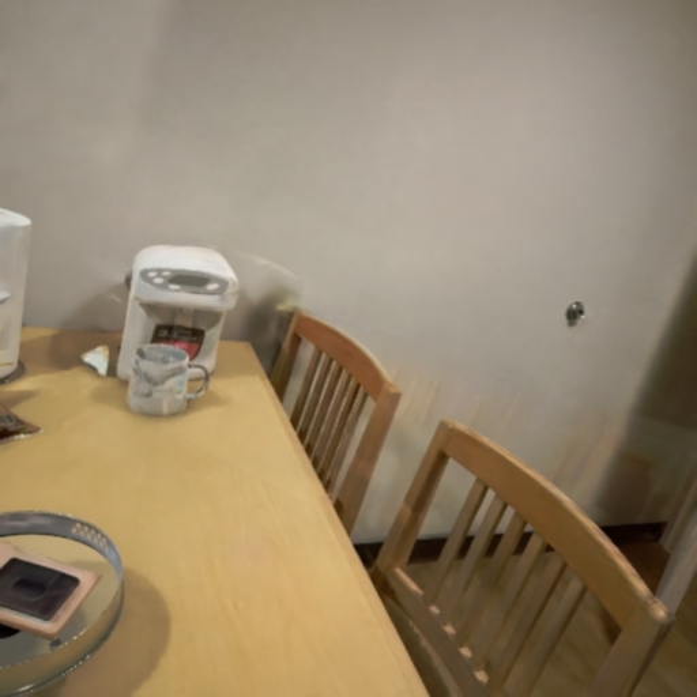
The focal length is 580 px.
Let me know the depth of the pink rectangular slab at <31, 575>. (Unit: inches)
22.0

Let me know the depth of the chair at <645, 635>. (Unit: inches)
25.5

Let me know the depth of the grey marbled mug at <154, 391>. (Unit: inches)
38.9

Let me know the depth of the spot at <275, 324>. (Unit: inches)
57.8

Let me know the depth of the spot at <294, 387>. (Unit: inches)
61.3

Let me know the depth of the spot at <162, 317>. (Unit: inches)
43.3

